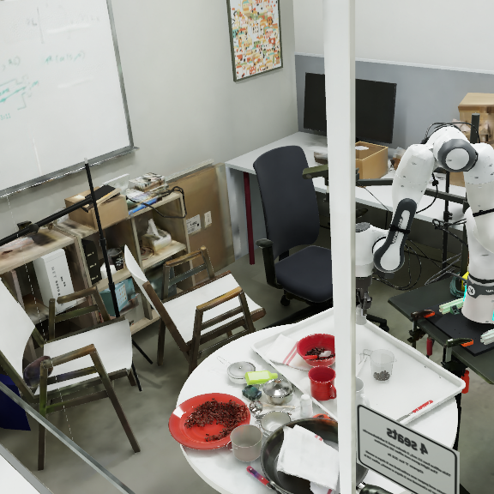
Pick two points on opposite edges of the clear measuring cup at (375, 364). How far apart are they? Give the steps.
Physical size ≈ 9.0 cm
Edges: (372, 373), (381, 349)
Size in pixels = √((381 − 372)² + (373 − 349)²) = 26 px
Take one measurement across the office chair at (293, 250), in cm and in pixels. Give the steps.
Physical size ≈ 98.6 cm
Edges: (286, 145), (298, 319)
Size in pixels = √((298 − 286)² + (319 − 145)²) = 174 px
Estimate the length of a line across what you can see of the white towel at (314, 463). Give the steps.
Physical size ≈ 17.6 cm
Edges: (283, 443), (337, 478)
Size in pixels = √((337 − 283)² + (478 − 443)²) = 64 px
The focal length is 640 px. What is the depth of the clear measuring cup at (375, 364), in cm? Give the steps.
Distance = focal length × physical size ÷ size in pixels = 640 × 9.0 ÷ 26 = 221.5 cm
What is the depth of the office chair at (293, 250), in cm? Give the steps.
Distance = focal length × physical size ÷ size in pixels = 640 × 98.6 ÷ 174 = 362.7 cm
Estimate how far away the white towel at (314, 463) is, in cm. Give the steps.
Distance = focal length × physical size ÷ size in pixels = 640 × 17.6 ÷ 64 = 176.0 cm
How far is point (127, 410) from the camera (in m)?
3.254
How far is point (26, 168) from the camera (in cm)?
328.7
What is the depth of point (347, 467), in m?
1.184
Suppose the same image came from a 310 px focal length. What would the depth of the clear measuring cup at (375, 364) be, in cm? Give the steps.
Distance = focal length × physical size ÷ size in pixels = 310 × 9.0 ÷ 26 = 107.3 cm
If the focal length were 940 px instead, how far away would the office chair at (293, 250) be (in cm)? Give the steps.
Distance = focal length × physical size ÷ size in pixels = 940 × 98.6 ÷ 174 = 532.7 cm
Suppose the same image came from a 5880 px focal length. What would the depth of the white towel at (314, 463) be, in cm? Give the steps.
Distance = focal length × physical size ÷ size in pixels = 5880 × 17.6 ÷ 64 = 1617.0 cm
